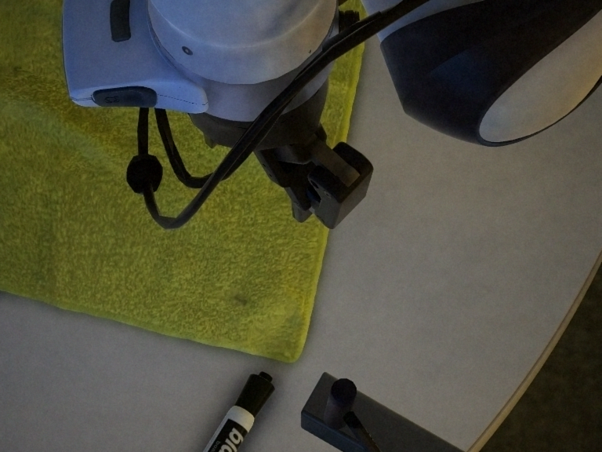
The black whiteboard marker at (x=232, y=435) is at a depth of 5ft.
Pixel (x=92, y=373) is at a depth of 5ft.
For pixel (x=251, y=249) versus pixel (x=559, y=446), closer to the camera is pixel (x=251, y=249).
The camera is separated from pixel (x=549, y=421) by 7ft.
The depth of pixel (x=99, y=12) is 4ft.
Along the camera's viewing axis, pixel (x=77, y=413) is 5ft out.
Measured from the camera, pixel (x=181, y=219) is 3ft away.
